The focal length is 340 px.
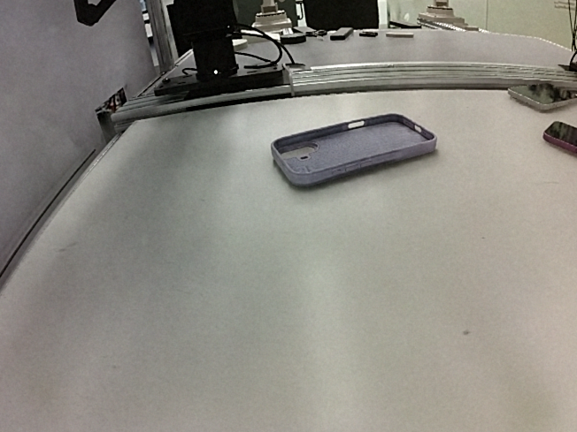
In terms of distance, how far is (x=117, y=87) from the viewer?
20.90 inches

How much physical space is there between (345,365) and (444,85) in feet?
1.56

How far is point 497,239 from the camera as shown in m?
0.20

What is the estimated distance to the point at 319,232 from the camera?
231mm

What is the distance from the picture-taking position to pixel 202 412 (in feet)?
0.46

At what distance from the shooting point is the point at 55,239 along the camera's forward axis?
0.837 ft

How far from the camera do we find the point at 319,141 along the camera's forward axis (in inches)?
12.96

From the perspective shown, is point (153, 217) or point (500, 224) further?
point (153, 217)

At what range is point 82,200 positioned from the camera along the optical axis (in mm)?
302

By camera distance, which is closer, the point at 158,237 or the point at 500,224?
the point at 500,224

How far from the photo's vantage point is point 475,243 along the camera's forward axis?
20.4 cm

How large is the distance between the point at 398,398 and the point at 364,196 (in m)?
0.16

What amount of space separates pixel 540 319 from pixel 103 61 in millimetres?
639

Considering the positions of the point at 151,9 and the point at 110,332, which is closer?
the point at 110,332

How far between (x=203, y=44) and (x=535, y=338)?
498 millimetres

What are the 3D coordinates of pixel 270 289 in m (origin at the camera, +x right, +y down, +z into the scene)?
(-0.011, 0.043, 0.196)

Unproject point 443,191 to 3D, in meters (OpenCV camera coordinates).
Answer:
(0.123, -0.019, 0.252)
